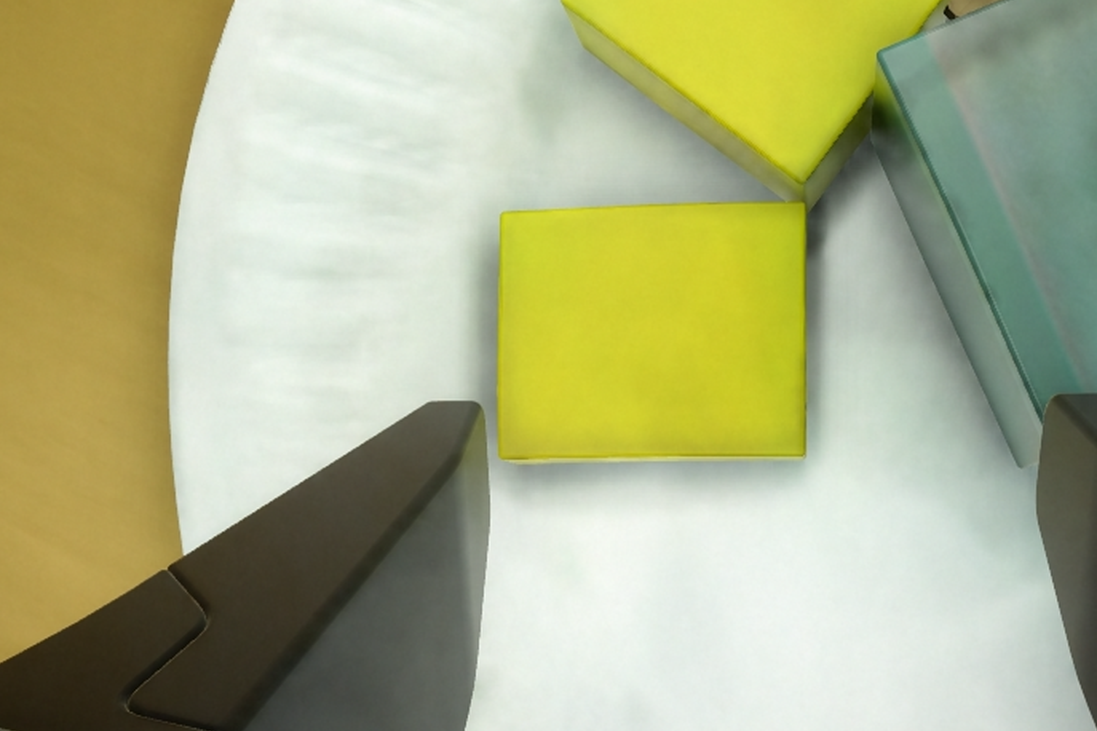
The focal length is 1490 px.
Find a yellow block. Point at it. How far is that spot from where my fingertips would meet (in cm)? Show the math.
Where the fingertips would meet: at (764, 464), depth ≈ 11.3 cm
Yellow block: at (645, 308), depth ≈ 15.7 cm
Forward = object depth - fingertip depth = 15.7 - 11.3 = 4.4 cm
Right of the fingertips ≈ -0.9 cm
Down from the fingertips ≈ -1.2 cm
Distance = √(forward² + right² + down²) = √(4.4² + (-0.9)² + (-1.2)²) = 4.6 cm
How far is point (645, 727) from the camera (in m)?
0.166
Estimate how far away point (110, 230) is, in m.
0.183
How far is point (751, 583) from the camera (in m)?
0.165
